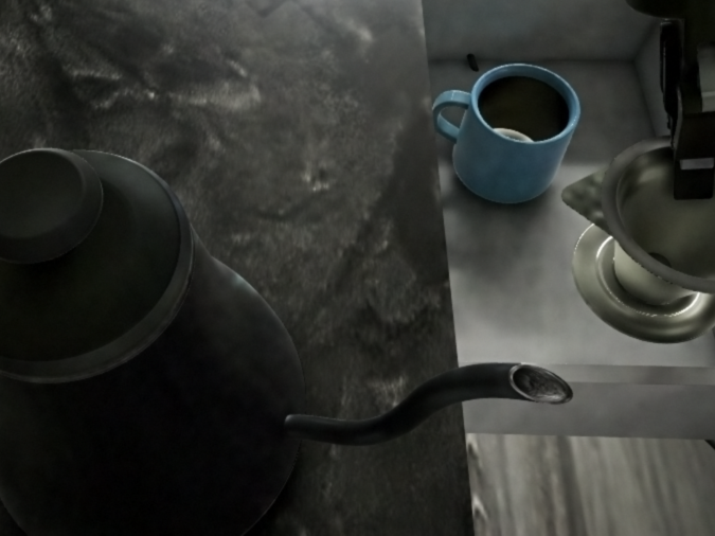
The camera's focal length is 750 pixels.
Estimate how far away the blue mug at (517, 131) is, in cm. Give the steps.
True size ≈ 10.6 cm
Edge pixels: (453, 162), (579, 102)
Apparent size = √((579 − 453)² + (162 − 102)²) = 140 px
Distance = focal length × true size / apparent size = 750 × 10.6 / 140 = 56.8 cm
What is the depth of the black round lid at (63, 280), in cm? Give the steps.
True size ≈ 6.5 cm
Edge pixels: (63, 150), (63, 376)
Apparent size = 376 − 150 = 226 px
Distance = focal length × true size / apparent size = 750 × 6.5 / 226 = 21.6 cm
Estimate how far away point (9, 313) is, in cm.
21.8
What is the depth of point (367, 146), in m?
0.454
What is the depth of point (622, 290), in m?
0.496
